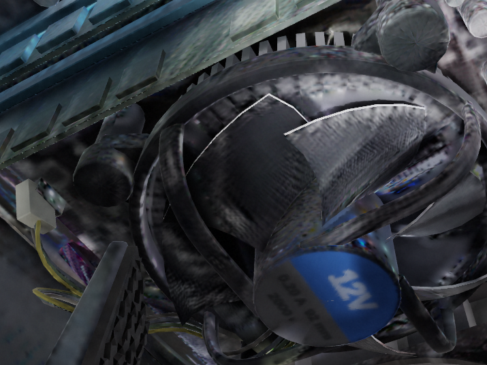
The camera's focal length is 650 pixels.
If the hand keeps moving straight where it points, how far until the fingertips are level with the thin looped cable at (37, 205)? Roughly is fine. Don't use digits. Three centimetres
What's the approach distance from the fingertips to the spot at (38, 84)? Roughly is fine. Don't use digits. Three centimetres
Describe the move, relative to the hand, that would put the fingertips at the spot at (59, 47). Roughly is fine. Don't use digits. Left: six centimetres / up: five centimetres / forward: one centimetre
